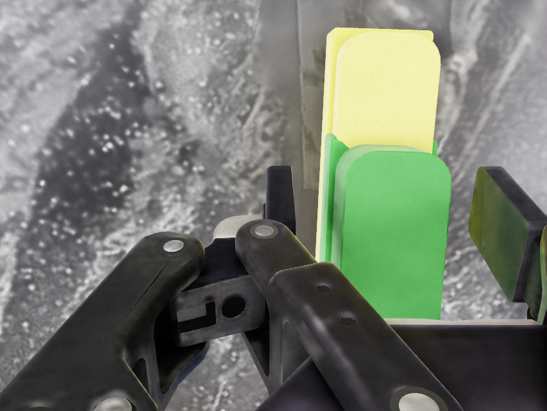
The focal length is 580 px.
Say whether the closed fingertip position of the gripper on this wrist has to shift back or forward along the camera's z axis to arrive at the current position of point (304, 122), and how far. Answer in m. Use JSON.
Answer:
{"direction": "forward", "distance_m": 0.056}

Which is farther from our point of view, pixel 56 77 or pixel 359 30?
pixel 56 77

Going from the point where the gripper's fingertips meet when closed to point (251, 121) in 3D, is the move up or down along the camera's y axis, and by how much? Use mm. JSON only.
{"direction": "up", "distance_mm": 29}

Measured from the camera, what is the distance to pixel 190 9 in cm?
21.9

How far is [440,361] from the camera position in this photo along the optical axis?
0.290 ft

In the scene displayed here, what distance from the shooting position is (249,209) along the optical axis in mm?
237

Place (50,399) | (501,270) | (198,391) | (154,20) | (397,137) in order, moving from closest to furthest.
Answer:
(50,399), (501,270), (397,137), (154,20), (198,391)

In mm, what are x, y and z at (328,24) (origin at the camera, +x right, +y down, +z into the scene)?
(20, -68, 218)

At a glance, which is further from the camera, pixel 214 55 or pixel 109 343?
pixel 214 55

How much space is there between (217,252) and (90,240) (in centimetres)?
13.3

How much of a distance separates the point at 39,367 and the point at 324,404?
0.042 m

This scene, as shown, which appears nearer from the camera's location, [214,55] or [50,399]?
[50,399]

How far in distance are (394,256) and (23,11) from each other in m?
0.167

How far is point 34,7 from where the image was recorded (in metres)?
0.221

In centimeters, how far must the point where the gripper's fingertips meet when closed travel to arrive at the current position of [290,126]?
6.7

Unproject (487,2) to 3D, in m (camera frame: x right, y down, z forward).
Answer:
(0.079, -0.075, 0.214)

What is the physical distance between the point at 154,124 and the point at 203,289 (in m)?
0.128

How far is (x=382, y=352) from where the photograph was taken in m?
0.081

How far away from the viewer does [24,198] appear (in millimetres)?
239

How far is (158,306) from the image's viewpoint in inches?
4.10

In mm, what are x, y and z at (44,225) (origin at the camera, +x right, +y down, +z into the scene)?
(-95, 8, 242)

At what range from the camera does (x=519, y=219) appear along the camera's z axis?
0.136 meters

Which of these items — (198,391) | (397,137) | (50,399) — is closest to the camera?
(50,399)

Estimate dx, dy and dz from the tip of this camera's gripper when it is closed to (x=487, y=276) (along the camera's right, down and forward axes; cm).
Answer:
(5.7, 3.3, 6.9)

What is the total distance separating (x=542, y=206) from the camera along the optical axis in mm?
231

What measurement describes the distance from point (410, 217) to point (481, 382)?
72 mm

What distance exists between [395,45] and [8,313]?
196 millimetres
